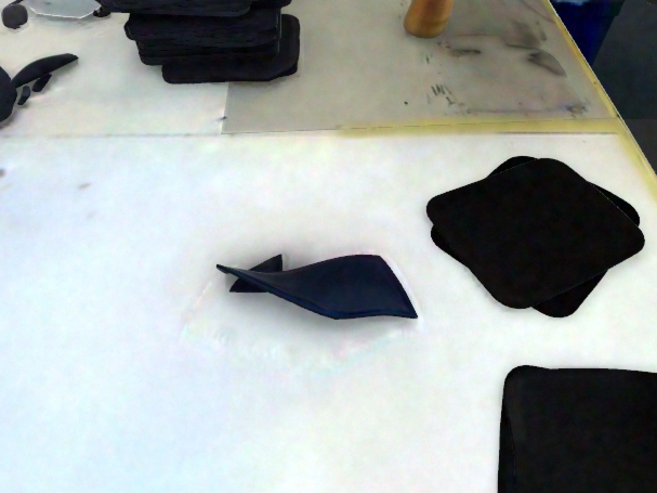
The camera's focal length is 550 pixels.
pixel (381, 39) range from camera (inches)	23
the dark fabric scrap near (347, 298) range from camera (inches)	14
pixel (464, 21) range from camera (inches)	23
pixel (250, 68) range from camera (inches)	20
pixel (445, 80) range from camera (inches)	21
